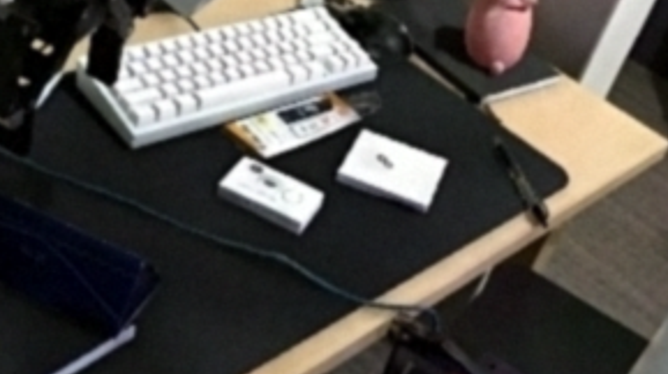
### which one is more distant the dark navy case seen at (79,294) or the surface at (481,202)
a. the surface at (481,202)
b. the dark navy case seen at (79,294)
a

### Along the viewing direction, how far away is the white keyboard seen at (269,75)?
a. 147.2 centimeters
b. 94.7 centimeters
b

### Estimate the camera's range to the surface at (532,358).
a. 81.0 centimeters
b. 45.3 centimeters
a

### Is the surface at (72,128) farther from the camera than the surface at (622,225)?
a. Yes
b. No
b

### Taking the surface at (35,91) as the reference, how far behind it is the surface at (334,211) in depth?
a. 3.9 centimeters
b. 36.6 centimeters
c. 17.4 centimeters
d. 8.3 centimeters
b

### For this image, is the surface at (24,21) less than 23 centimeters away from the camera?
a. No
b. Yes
a

